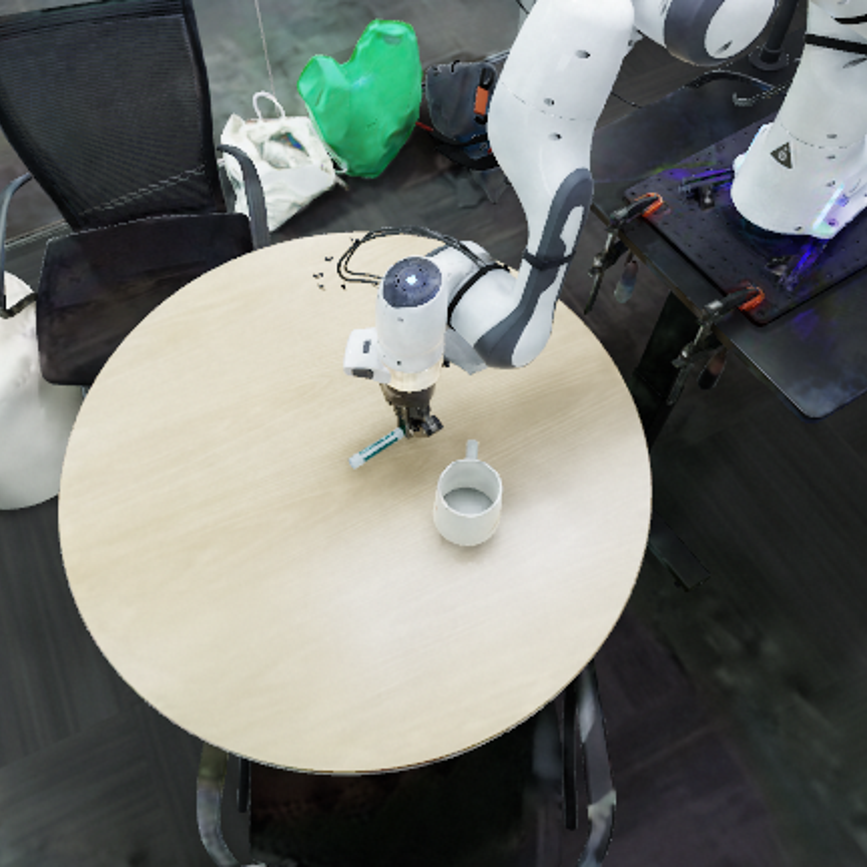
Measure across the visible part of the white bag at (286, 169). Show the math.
Physical span ≈ 30.4 cm
Endpoints: (252, 118), (308, 201)
Apparent span = √((308 - 252)² + (201 - 118)²) = 100 px
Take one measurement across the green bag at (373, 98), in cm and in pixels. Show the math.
Physical span ≈ 36.1 cm
Endpoints: (317, 133), (421, 70)
Apparent span = √((421 - 317)² + (133 - 70)²) = 122 px
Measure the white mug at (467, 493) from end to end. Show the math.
Physical span ≈ 14.9 cm
Endpoints: (467, 444), (467, 545)
Apparent span = 545 - 444 = 101 px
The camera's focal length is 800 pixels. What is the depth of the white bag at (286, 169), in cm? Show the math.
Depth = focal length · physical span / apparent span = 800 · 30.4 / 100 = 243.2 cm
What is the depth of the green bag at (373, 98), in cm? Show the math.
Depth = focal length · physical span / apparent span = 800 · 36.1 / 122 = 236.7 cm
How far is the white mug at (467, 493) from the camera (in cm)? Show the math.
Depth = focal length · physical span / apparent span = 800 · 14.9 / 101 = 118.0 cm
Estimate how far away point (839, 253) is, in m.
1.173
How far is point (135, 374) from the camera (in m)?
1.362
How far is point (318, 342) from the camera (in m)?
1.364
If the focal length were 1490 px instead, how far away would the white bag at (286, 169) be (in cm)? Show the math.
Depth = focal length · physical span / apparent span = 1490 · 30.4 / 100 = 453.0 cm
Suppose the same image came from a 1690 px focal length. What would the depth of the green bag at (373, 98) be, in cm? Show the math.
Depth = focal length · physical span / apparent span = 1690 · 36.1 / 122 = 500.1 cm
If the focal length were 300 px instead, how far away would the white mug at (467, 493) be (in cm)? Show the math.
Depth = focal length · physical span / apparent span = 300 · 14.9 / 101 = 44.3 cm
